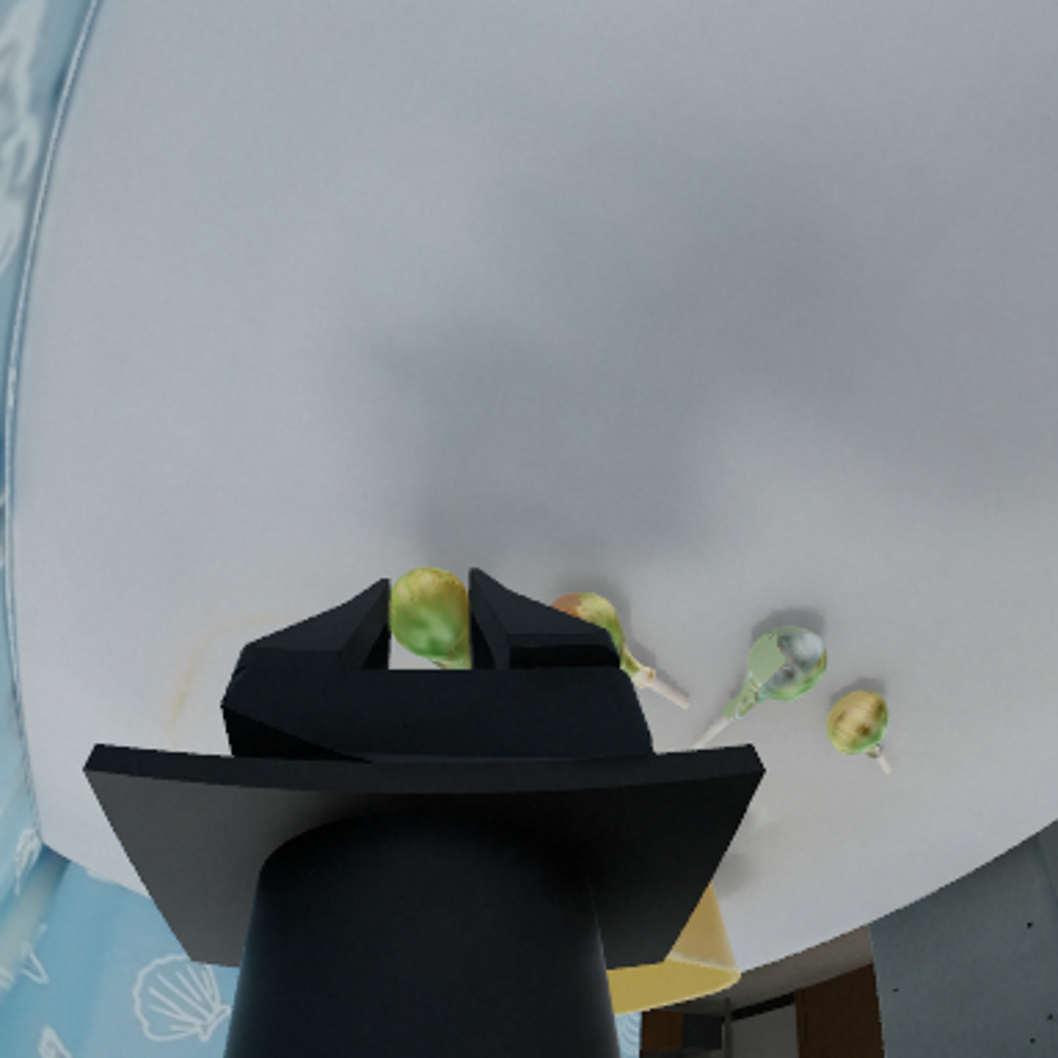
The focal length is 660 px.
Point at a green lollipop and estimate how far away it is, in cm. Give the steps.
Pixel: (431, 635)
Edges: (431, 567), (431, 660)
Apparent size = 660 - 567 = 93 px
Real size: about 2.7 cm
Distance = focal length * real size / apparent size = 660 * 2.7 / 93 = 19.2 cm
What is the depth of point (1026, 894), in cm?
28.7
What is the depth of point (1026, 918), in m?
0.275
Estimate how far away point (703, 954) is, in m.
0.266
